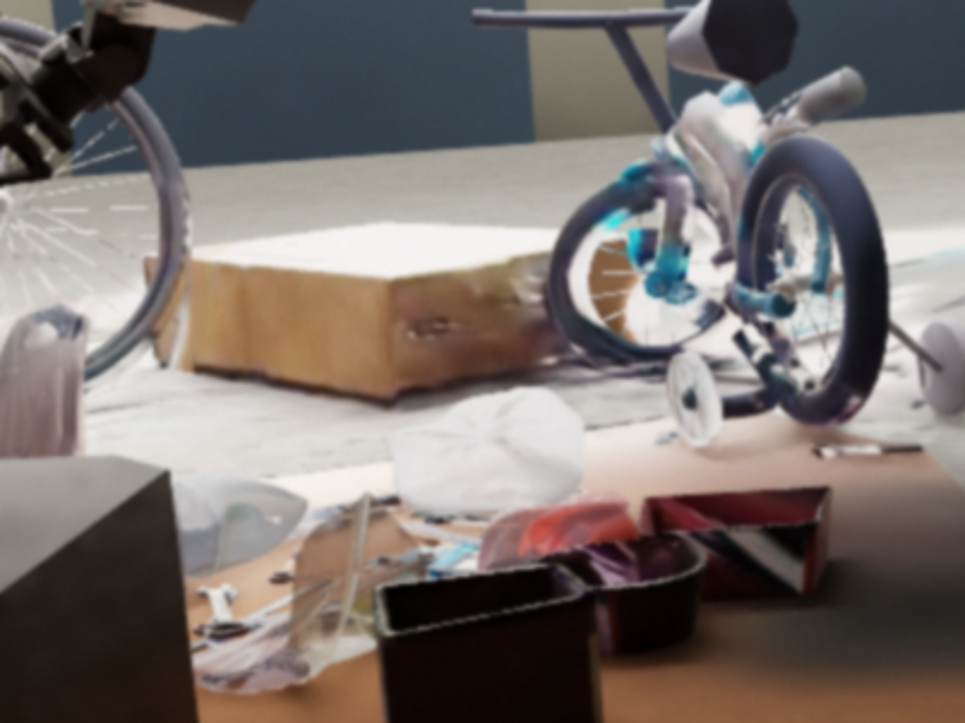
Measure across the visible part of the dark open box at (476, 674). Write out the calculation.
Real size ≈ 17.5 cm
Edges: (379, 686), (599, 659)
Size in pixels = √((599 − 379)² + (686 − 659)²) = 222 px
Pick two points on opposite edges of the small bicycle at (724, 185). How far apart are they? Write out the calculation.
Real size ≈ 54.7 cm
Edges: (676, 9), (787, 415)
Size in pixels = √((787 − 676)² + (415 − 9)²) = 421 px
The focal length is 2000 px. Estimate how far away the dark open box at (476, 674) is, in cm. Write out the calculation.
Depth = focal length × real size / size in pixels = 2000 × 17.5 / 222 = 157.7 cm
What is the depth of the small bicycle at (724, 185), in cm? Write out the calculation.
Depth = focal length × real size / size in pixels = 2000 × 54.7 / 421 = 259.9 cm
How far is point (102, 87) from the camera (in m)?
1.825
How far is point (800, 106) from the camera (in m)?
2.540
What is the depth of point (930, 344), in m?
2.655
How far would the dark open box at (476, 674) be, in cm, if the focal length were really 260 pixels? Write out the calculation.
Depth = focal length × real size / size in pixels = 260 × 17.5 / 222 = 20.5 cm
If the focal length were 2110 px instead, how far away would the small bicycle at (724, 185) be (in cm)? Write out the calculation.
Depth = focal length × real size / size in pixels = 2110 × 54.7 / 421 = 274.1 cm
